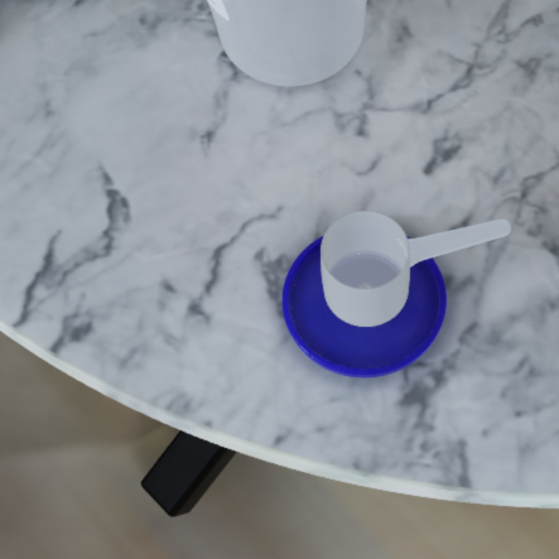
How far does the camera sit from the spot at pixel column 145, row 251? 27.8 inches
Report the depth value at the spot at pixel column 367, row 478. 25.3 inches
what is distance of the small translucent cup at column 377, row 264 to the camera 27.1 inches
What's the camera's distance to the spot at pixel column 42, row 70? 30.0 inches
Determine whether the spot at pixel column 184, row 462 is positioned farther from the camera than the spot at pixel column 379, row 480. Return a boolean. True
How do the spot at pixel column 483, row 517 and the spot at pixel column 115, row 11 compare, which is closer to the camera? The spot at pixel column 115, row 11
